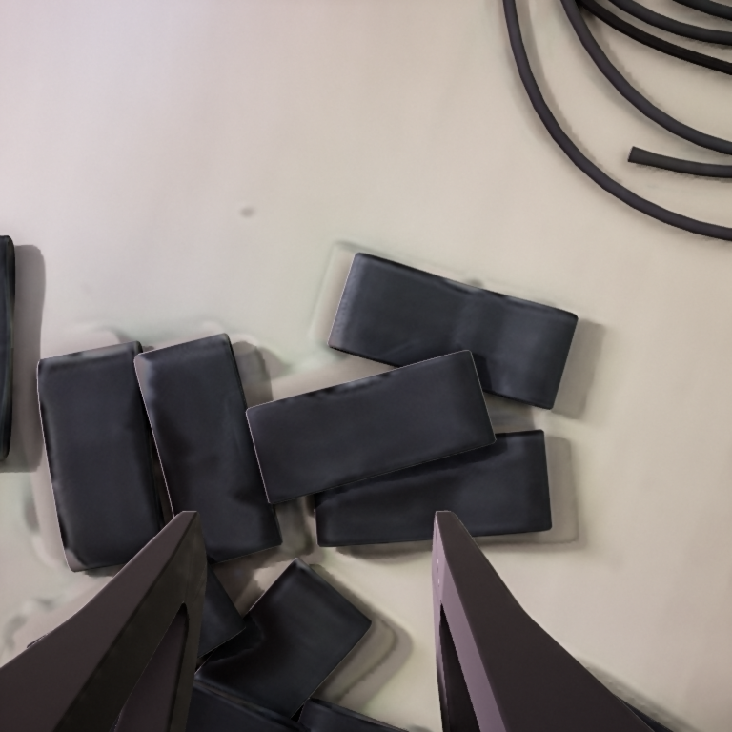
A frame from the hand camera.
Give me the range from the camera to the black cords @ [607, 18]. It's roughly 20.5 centimetres from the lens.
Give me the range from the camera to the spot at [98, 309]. It's roughly 20.1 centimetres from the lens.
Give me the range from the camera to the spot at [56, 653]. It's roughly 8.8 centimetres from the lens.
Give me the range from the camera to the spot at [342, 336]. It's roughly 19.4 centimetres from the lens.
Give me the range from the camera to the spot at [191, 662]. It's roughly 12.3 centimetres from the lens.
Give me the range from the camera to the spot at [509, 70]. It's roughly 20.7 centimetres from the lens.
